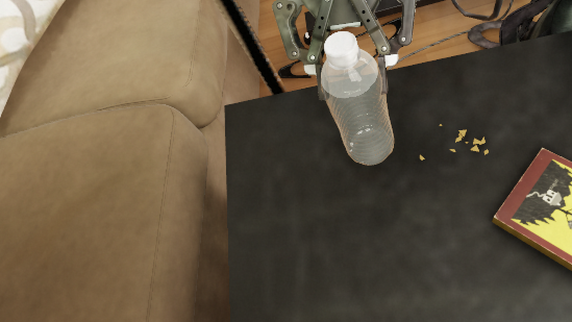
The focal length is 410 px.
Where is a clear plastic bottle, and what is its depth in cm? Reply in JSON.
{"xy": [369, 116], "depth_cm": 42.0}
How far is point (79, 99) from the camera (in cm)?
75.3
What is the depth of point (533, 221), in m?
0.457
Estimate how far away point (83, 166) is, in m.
0.666
